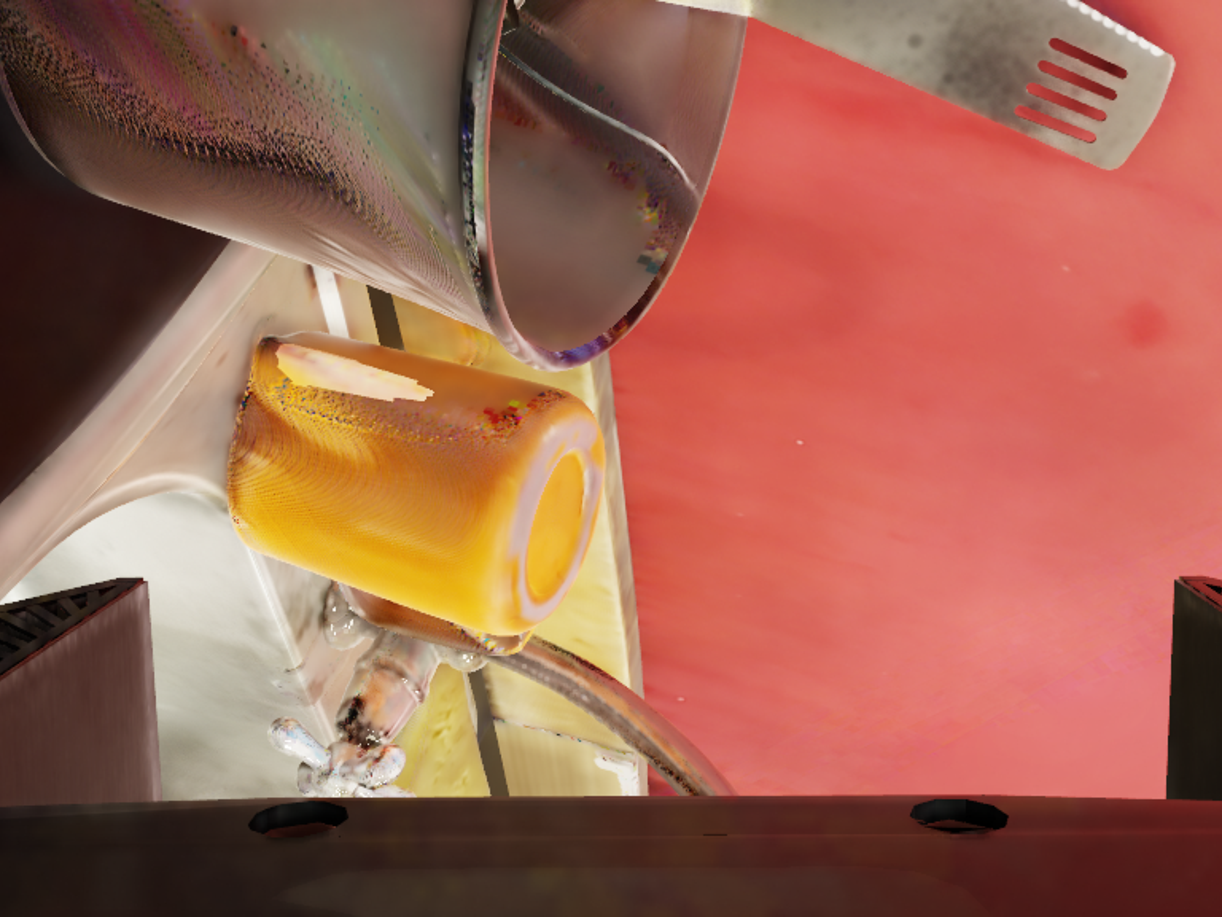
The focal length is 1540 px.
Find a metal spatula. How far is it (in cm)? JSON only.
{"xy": [923, 51], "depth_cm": 42.8}
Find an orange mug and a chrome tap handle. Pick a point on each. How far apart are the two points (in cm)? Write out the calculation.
Orange mug: at (473, 507), depth ≈ 47.1 cm
Chrome tap handle: at (323, 768), depth ≈ 55.5 cm
Difference in the image plane ≈ 11.7 cm
Depth difference = 55.5 − 47.1 = 8.4 cm
Total distance = √(difference in the image plane² + depth difference²) = √(11.7² + 8.4²) = 14.4 cm
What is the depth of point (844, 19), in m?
0.424
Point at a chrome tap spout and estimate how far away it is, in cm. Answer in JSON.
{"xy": [599, 698], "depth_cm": 56.8}
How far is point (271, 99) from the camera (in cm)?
31.5
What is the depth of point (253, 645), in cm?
58.2
